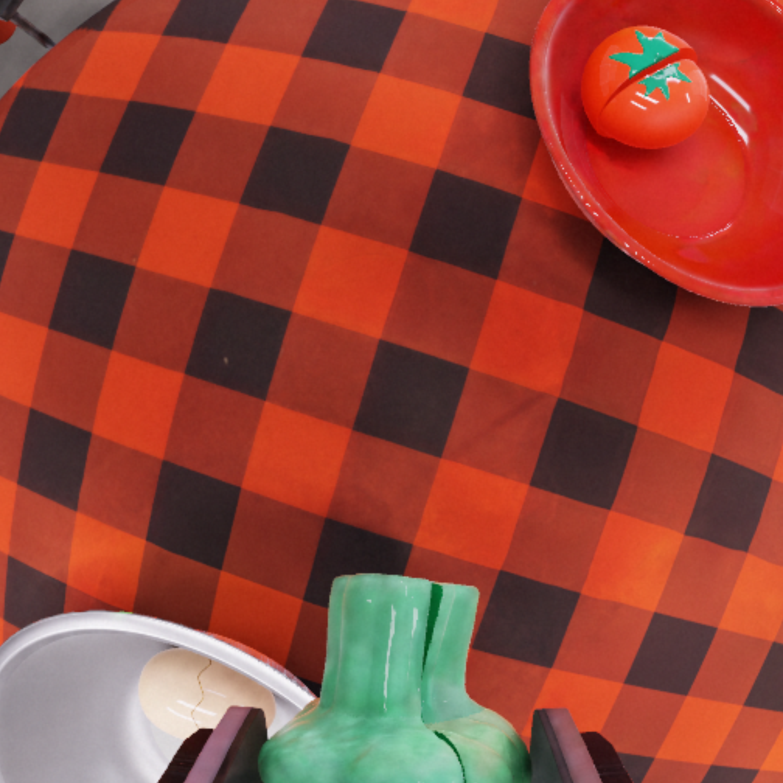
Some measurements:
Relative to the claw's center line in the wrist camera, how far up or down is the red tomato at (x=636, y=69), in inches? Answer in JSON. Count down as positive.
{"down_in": -8}

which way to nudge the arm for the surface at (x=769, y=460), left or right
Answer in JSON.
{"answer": "right"}

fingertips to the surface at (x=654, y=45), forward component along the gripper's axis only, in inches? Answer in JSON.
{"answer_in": 4}

